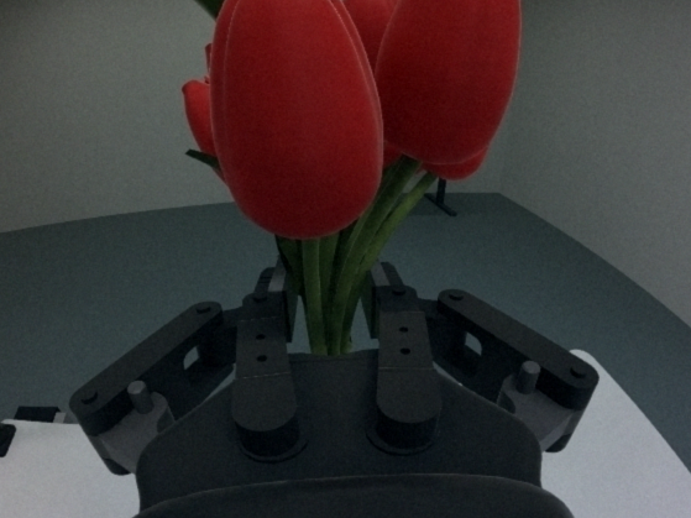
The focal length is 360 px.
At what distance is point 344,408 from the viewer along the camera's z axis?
2.76 inches

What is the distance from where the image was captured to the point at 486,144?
0.073 meters

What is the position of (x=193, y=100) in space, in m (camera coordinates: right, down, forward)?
(-0.055, -0.059, 0.115)

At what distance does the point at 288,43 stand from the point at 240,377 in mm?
63

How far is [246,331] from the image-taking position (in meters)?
0.087

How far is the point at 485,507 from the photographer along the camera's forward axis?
0.026 metres

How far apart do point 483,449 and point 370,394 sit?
27 mm

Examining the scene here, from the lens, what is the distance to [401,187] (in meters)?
0.092

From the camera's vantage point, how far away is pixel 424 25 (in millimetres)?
56

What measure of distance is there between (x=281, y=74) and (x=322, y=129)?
0.034 feet

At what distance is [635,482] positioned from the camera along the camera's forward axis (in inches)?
14.16

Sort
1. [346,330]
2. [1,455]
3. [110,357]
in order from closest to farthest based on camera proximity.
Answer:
[346,330], [1,455], [110,357]

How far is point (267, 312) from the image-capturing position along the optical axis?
4.17 inches

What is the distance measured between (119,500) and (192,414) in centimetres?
48.9

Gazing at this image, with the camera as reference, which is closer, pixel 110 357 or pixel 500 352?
pixel 500 352

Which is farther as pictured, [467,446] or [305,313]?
[305,313]

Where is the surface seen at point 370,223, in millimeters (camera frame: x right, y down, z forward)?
(7, -10, 102)

